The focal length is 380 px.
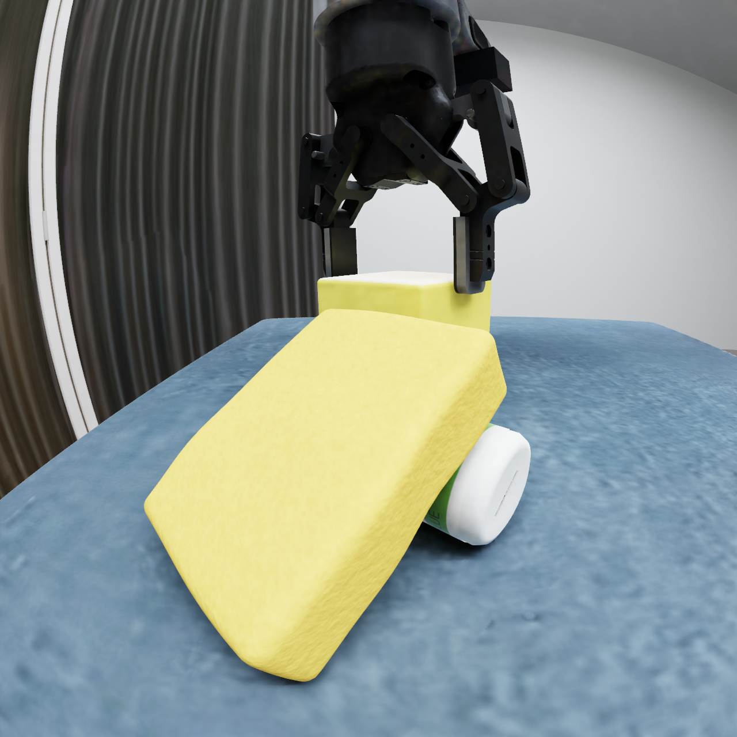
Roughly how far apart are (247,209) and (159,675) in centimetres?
61.7

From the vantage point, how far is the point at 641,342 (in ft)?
1.153

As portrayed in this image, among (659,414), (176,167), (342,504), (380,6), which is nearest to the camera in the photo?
(342,504)

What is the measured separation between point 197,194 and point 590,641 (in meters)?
0.648

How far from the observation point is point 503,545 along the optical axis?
0.356ft

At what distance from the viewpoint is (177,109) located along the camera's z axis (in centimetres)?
45.1

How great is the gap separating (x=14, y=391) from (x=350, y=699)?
0.559m

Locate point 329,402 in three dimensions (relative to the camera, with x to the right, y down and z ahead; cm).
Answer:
(-1.0, 0.8, 9.4)

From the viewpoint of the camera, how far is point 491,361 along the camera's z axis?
0.094 metres

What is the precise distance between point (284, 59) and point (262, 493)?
71.7 cm

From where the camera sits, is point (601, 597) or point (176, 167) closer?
point (601, 597)

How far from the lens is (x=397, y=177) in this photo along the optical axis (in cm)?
18.4

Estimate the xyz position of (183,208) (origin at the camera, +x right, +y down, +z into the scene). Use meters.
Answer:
(-0.287, -0.247, 0.510)

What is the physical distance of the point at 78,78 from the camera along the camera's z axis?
0.346 meters

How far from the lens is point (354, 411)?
88 millimetres

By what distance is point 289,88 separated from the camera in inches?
20.78

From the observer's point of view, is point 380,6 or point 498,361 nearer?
point 498,361
